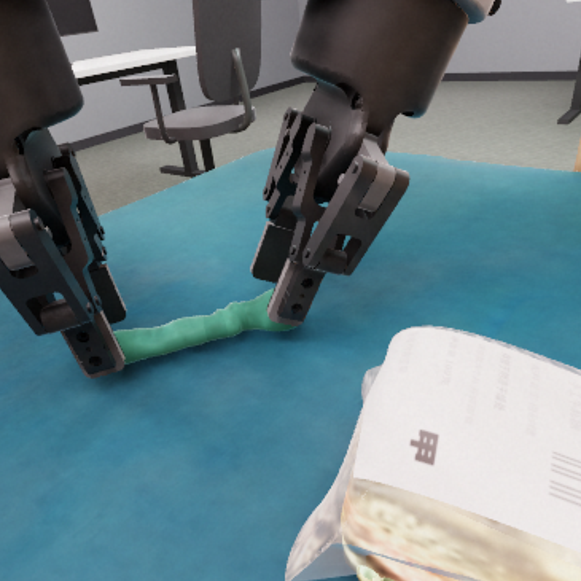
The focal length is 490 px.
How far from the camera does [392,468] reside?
138 mm

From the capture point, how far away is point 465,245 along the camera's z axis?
1.244ft

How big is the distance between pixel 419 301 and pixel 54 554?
241 mm

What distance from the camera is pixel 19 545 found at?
0.19 meters

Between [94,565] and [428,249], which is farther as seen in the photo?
[428,249]

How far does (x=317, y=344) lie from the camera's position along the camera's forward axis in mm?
287

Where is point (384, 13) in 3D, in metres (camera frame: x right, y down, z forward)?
(0.039, -0.114, 0.211)

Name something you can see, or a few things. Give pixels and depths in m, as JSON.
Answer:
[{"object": "packaged food", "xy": [457, 526], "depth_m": 0.125}]

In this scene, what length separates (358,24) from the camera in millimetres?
214

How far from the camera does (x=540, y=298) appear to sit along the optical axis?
1.003 feet

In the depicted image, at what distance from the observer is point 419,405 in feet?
0.47

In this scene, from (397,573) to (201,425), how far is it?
0.12 meters

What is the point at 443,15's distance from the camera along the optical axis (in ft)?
0.71

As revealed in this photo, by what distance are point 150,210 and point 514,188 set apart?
0.37 meters

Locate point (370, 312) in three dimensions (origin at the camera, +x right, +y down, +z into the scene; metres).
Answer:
(0.051, 0.016, 0.311)

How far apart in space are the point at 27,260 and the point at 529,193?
0.43 metres
